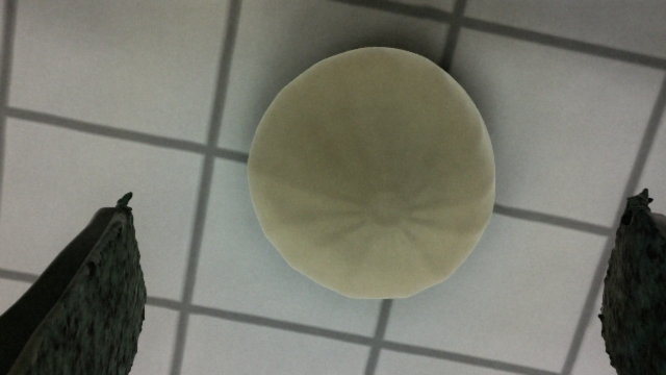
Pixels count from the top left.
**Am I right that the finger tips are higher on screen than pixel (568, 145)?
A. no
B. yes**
A.

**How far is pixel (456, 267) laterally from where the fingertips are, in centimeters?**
right: 1.8 centimeters

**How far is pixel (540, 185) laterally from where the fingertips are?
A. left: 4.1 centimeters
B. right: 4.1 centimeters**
B.

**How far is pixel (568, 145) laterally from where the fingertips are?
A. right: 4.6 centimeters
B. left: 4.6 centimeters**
A.

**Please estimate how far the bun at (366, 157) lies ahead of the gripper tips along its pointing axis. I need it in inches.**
0.7 inches

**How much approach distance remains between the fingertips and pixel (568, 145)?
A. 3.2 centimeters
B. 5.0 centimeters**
B.

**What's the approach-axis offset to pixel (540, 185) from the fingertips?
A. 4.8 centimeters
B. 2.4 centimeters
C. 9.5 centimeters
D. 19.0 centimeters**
A.

